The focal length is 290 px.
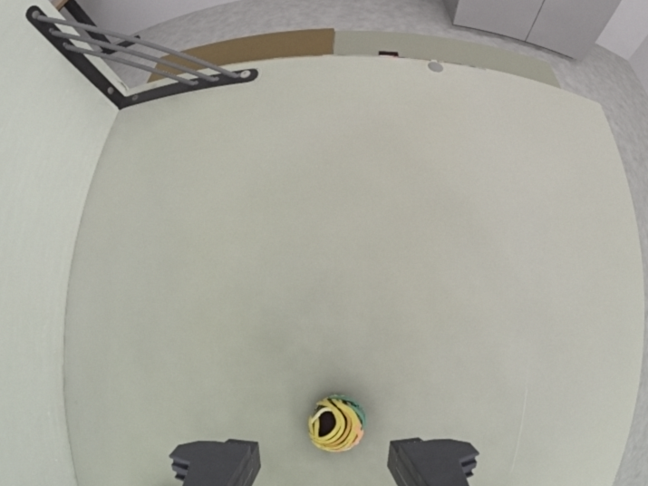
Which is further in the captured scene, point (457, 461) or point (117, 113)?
point (117, 113)

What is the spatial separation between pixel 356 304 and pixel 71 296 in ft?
0.91

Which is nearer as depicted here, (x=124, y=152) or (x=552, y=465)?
(x=552, y=465)

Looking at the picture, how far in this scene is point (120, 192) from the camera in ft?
0.75

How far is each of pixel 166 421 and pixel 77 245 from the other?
197 millimetres

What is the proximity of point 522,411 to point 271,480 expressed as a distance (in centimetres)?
18.8

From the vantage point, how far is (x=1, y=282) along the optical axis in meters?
0.13

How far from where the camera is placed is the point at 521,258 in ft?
0.58

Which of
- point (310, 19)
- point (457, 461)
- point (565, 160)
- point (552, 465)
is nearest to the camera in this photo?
point (457, 461)

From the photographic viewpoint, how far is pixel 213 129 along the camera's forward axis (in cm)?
23.1

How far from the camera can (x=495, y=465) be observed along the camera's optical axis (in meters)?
0.14

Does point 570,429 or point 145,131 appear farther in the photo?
point 145,131

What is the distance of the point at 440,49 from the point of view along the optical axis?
0.30 meters

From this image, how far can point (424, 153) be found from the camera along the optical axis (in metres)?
0.20

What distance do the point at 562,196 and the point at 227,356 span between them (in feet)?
0.95

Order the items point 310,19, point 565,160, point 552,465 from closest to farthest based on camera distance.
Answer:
point 552,465, point 565,160, point 310,19

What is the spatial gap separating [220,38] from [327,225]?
1.74m

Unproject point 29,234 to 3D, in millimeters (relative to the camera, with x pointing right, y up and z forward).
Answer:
(-266, 10, 165)

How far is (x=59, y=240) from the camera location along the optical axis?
7.96 inches

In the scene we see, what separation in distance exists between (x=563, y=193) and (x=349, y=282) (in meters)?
0.20

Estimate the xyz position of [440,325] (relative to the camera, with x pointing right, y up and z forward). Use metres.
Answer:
(0.076, -0.053, 0.174)

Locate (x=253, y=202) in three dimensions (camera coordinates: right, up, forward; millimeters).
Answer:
(-52, 30, 209)

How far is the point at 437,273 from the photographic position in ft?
0.60
